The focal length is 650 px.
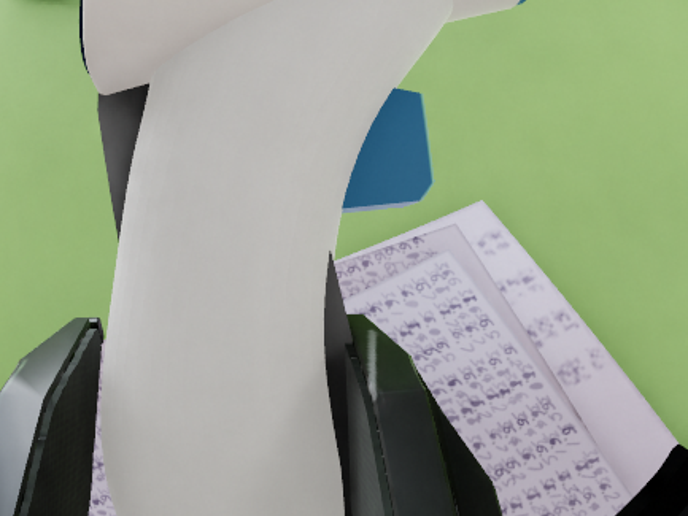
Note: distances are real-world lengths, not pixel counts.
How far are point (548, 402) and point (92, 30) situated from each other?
0.156m

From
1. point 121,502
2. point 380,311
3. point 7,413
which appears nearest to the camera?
point 7,413

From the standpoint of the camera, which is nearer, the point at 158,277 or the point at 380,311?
the point at 158,277

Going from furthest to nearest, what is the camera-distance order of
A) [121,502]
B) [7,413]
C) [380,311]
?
[380,311]
[121,502]
[7,413]

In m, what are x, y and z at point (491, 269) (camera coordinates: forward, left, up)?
(0.198, -0.045, -0.004)

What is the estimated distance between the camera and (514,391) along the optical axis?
186 mm

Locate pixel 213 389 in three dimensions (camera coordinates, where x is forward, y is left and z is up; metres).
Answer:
(0.097, 0.019, -0.020)

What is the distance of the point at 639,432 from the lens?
0.589ft

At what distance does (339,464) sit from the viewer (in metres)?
0.104

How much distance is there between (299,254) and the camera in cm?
10.2

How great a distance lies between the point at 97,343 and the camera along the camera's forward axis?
0.353 feet

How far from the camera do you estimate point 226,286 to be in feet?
0.320

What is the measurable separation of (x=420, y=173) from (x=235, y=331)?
0.042 meters

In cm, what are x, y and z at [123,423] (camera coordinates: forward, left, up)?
(9.7, 3.3, -2.7)

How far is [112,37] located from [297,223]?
42mm

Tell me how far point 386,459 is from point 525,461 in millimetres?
118

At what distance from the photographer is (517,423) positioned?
184mm

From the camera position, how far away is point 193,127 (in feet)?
0.323

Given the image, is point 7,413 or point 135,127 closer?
point 7,413

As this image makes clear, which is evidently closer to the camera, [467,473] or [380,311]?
[467,473]

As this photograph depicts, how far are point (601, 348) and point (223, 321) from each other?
0.132 m

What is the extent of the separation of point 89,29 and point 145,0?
1.0 cm

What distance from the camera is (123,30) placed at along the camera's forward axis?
94 mm
